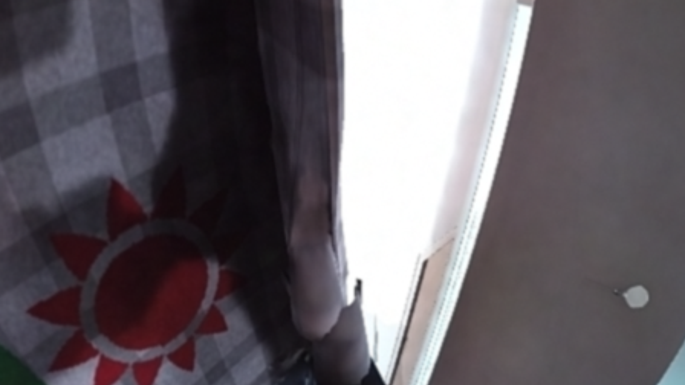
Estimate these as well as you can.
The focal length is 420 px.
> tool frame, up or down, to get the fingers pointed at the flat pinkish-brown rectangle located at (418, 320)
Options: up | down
down
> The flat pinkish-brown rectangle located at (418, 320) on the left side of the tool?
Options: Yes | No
No
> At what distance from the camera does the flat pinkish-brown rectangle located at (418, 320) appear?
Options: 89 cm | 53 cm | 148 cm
53 cm
